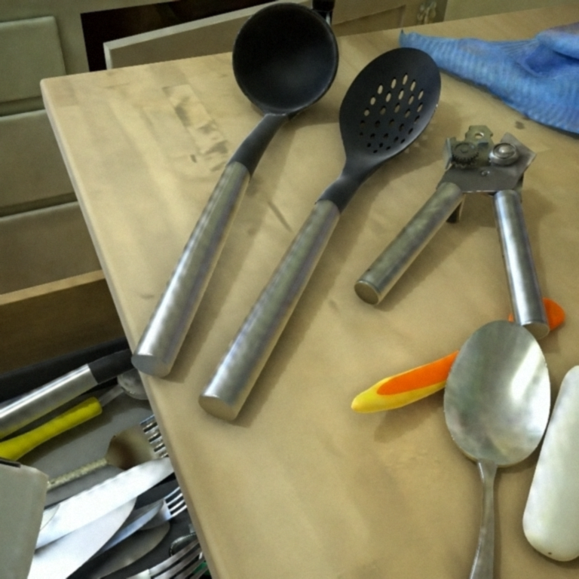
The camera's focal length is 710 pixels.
Prompt: Give me the difference in range between the ladle at x=287, y=67 and the orange yellow handled utensil at x=383, y=393, the first being farther. (in cm) Answer in JSON.
Response: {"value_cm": 23.7}

Prompt: What distance separates the silver handled utensil at x=58, y=391 from the camera (cm)? Answer in JSON.
Response: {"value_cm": 53.7}

Prompt: The steel spoon at x=485, y=393 from the orange yellow handled utensil at x=383, y=393, distance (cm)? Answer in JSON.
Response: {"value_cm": 6.4}

Prompt: Not the pixel distance, the real one: how far is the slotted kitchen utensil at x=230, y=401 from the ladle at x=287, y=67 (cm)? Answer in JSON.
Response: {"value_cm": 33.4}

Prompt: Which sits in front relative to the camera, the slotted kitchen utensil at x=230, y=401 or the spot at pixel x=356, y=108? Answer in JSON.
Response: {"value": "slotted kitchen utensil at x=230, y=401"}

